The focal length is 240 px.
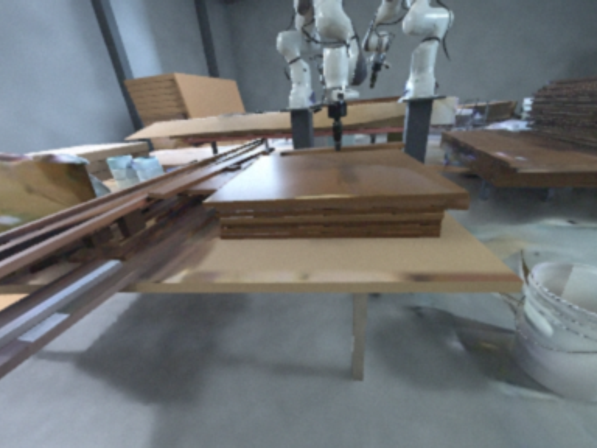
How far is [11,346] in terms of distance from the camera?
1.322 ft

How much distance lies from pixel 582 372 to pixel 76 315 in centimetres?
139.4

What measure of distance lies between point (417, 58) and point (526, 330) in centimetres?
130.3

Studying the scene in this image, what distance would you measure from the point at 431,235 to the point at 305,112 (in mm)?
1082

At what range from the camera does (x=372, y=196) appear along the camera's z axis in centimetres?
64.6

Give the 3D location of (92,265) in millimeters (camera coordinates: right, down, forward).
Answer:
(-502, 99, 590)

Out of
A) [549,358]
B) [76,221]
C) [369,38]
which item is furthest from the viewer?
[369,38]

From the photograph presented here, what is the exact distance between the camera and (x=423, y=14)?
3.717ft

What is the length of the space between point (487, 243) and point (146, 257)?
203.9 cm

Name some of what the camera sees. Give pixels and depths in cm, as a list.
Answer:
- large brown board (366, 182): 75.4 cm
- white bucket (580, 330): 73.5 cm

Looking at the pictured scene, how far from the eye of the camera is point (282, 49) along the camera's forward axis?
133.4 cm

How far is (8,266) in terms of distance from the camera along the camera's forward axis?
0.455m

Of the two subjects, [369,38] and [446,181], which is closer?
[446,181]

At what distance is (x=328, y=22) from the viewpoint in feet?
3.074

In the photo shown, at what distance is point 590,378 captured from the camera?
0.775 metres

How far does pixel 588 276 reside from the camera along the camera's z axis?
887 mm

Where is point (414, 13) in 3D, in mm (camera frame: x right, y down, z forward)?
(538, -986, 1134)
